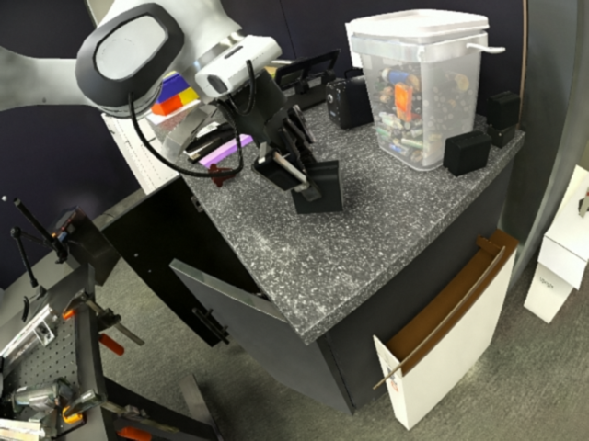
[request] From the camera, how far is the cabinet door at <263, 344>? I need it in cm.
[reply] 58.3 centimetres.
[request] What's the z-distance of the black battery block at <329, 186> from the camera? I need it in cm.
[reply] 37.9 centimetres.
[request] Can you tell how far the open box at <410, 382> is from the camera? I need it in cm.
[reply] 54.9 centimetres.
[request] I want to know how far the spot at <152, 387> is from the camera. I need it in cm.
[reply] 116.0 centimetres.
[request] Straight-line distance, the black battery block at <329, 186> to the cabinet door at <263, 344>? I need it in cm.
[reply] 38.2 centimetres.
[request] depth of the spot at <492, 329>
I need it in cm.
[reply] 84.9 centimetres.
